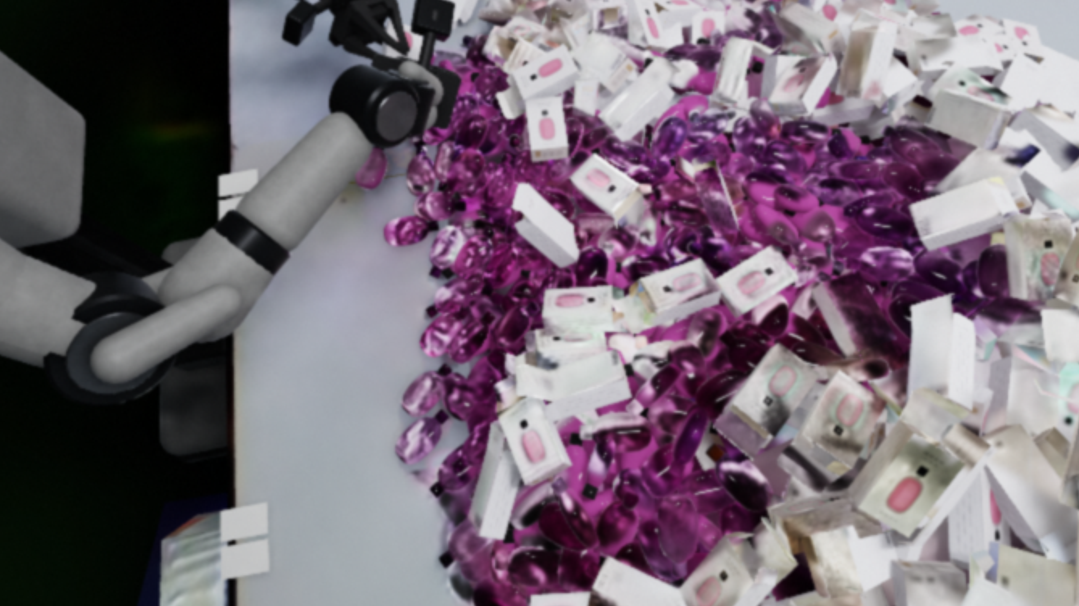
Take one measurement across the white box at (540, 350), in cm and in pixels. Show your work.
True size ≈ 11.9 cm
Edge pixels: (506, 360), (604, 332)
Size in the image = sqrt((604 - 506)^2 + (360 - 332)^2) = 102 px
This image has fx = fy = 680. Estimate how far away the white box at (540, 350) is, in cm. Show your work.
Distance from the camera = focal length * true size / size in the image = 680 * 11.9 / 102 = 79.3 cm
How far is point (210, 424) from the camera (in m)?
1.383
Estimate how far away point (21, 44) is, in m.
2.018
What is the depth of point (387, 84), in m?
0.586
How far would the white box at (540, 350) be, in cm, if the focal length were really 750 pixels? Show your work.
Distance from the camera = focal length * true size / size in the image = 750 * 11.9 / 102 = 87.5 cm
